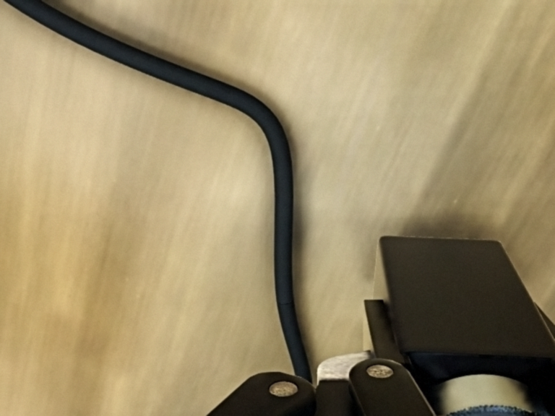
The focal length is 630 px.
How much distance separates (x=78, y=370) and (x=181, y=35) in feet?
0.42

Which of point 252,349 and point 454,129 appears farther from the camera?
point 252,349

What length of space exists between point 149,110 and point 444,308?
0.10m

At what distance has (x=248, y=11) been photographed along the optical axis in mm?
169

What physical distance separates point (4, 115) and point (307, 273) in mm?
104

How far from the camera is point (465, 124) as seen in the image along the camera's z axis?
18.0 centimetres

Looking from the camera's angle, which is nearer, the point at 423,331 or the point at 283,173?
the point at 423,331

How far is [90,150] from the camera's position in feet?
0.62

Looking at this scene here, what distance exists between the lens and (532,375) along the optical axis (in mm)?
129

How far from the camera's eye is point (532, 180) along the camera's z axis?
0.19 m

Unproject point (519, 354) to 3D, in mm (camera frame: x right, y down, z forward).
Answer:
(50, 30, 130)

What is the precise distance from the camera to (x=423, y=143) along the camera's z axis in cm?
18.3

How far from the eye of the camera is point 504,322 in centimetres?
14.0

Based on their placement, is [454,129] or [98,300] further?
[98,300]

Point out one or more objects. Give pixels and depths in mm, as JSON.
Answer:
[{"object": "black power cord", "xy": [96, 42], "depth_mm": 169}]

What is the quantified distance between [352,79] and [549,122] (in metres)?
0.06

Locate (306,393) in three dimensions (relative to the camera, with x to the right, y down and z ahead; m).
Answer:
(0.005, 0.033, 0.113)

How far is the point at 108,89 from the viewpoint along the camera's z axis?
7.12 inches
